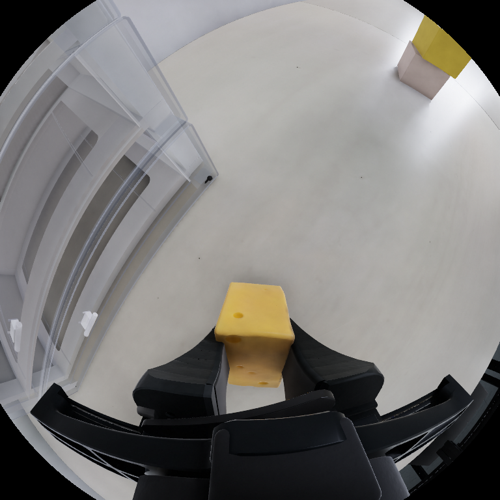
What's the straight-line gap from fingertip to the pale pink cube @ (405,81)? Answer in inches. Tell me briefly. Answer: Estimated at 14.5 inches.
